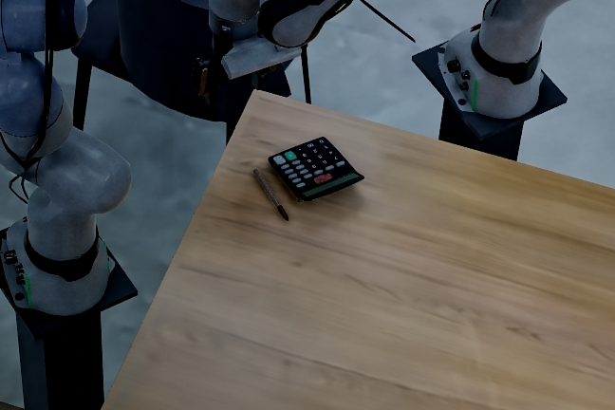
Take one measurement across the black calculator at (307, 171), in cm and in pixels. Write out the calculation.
True span ≈ 12.3 cm
Endpoints: (282, 182), (344, 157)
Apparent span = √((344 − 282)² + (182 − 157)²) = 67 px
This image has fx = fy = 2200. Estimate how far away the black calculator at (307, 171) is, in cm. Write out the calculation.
Distance from the camera = focal length × true span / apparent span = 2200 × 12.3 / 67 = 403.9 cm
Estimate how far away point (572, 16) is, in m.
5.279
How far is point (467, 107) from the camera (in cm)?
401.9
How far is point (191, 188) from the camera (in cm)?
485.8
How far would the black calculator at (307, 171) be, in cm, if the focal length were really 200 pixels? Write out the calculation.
Distance from the camera = focal length × true span / apparent span = 200 × 12.3 / 67 = 36.7 cm
